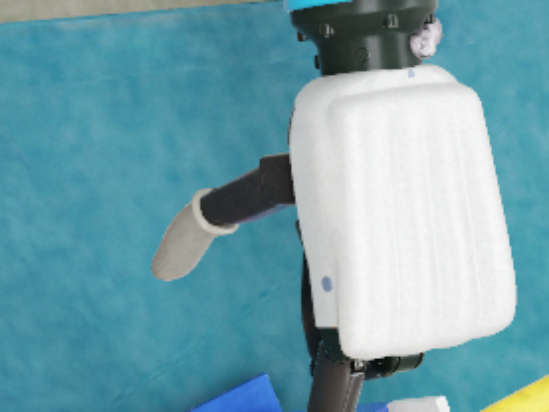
Is the spot at (88, 135) less than 9 feet away from where the picture was taken?
yes
Depth of the spot at (60, 270) from the viewer? Use feet.
4.9
What's the z-distance of the spot at (76, 167) from the camera? Use feet.
4.9
What's the range from the camera to the spot at (106, 24)? Use feet.
4.9
The spot at (80, 377) is how far from the camera? Use feet.
4.9
What's the z-distance of the spot at (383, 317) from the camera? Use feet.
4.0
